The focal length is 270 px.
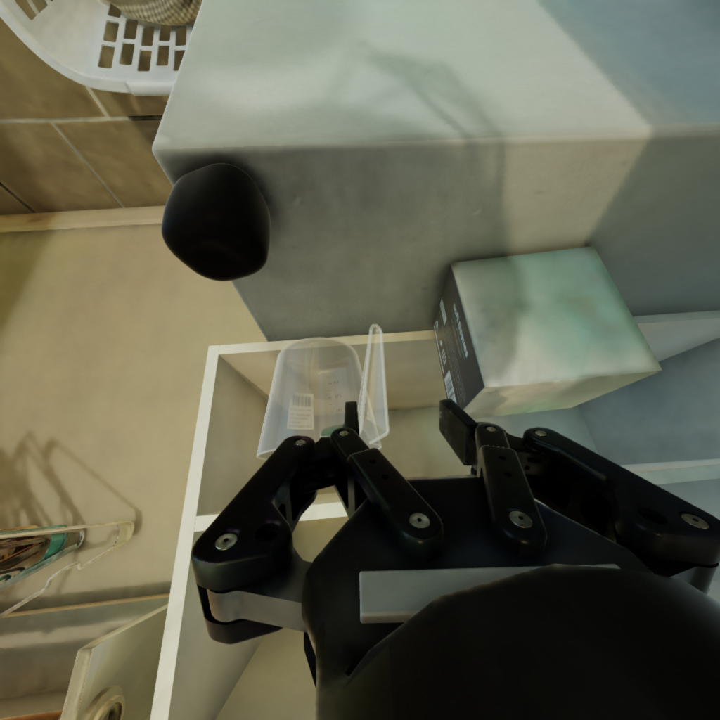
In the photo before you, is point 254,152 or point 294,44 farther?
point 294,44

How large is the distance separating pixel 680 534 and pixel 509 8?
366 millimetres

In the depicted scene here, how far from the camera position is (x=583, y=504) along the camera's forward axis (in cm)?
10.0

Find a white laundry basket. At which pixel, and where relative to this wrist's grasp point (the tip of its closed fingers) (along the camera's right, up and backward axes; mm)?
[66,42], offset (-558, 612, -325)

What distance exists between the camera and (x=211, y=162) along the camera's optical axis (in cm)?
15.0

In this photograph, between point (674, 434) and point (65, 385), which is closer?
point (674, 434)

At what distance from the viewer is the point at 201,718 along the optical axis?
24.5 cm

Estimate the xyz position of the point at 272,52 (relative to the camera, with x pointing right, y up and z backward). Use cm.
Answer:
(-6.0, 20.9, -18.5)

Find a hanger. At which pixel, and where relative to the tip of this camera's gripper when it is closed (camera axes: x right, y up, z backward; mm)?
(51, 560), offset (-624, -358, -359)

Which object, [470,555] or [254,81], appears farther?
[254,81]

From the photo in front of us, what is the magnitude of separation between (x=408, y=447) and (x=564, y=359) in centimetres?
50.1

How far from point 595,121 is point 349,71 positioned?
15.3 centimetres

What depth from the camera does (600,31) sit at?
206 millimetres

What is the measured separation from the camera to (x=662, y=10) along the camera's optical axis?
22.4cm

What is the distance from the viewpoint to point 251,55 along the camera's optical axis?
18.3 cm

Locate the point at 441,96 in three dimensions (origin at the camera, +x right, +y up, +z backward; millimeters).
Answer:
(49, 160, -166)

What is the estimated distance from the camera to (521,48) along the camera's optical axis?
0.632 ft

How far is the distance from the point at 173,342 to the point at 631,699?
3.096ft

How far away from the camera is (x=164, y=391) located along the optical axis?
721 millimetres
